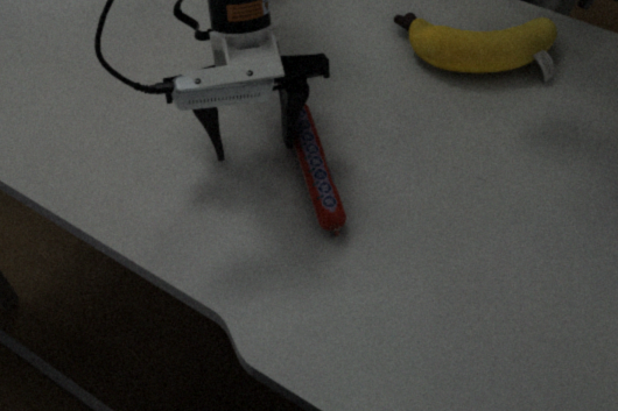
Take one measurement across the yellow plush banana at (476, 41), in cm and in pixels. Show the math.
Real size ≈ 15.9 cm
Endpoints: (409, 35), (547, 49)
Size in pixels = √((547 - 409)² + (49 - 35)²) = 139 px
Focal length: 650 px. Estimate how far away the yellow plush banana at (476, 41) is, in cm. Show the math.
Depth = focal length · real size / size in pixels = 650 · 15.9 / 139 = 74.4 cm
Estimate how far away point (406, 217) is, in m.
0.66
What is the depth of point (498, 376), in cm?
55.8
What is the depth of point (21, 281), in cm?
147.3
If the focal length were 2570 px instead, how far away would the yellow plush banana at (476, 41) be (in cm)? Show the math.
Depth = focal length · real size / size in pixels = 2570 · 15.9 / 139 = 294.0 cm
